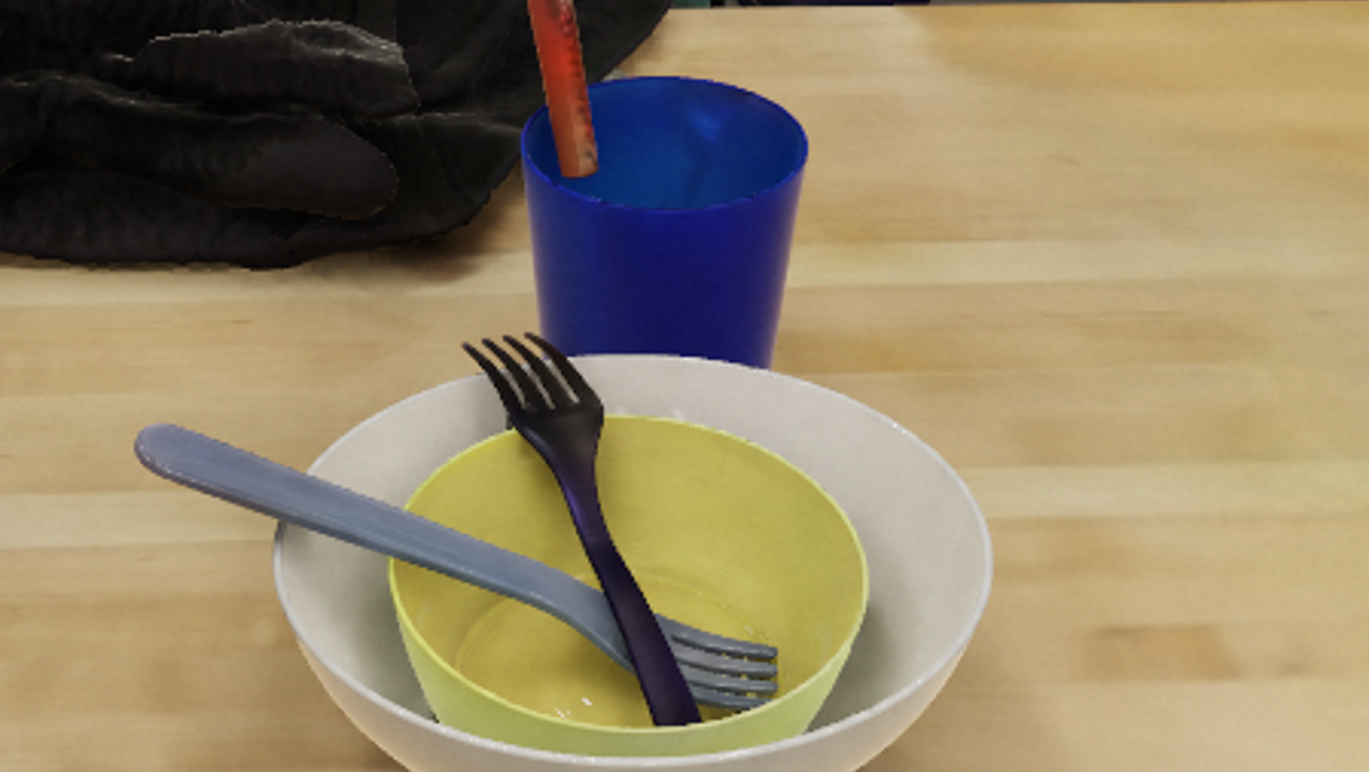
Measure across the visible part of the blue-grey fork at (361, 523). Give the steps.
Actual size ≈ 12.8 cm
Opposite edges: (140, 431), (618, 631)
Size in the image = √((618 − 140)² + (631 − 431)²) = 518 px
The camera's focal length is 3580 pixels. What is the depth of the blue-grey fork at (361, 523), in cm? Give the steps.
Distance from the camera = focal length × actual size ÷ size in the image = 3580 × 12.8 ÷ 518 = 88.5 cm
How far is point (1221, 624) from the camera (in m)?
0.991
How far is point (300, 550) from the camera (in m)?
0.883
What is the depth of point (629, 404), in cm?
95.7
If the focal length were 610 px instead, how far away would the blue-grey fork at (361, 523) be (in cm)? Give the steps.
Distance from the camera = focal length × actual size ÷ size in the image = 610 × 12.8 ÷ 518 = 15.1 cm
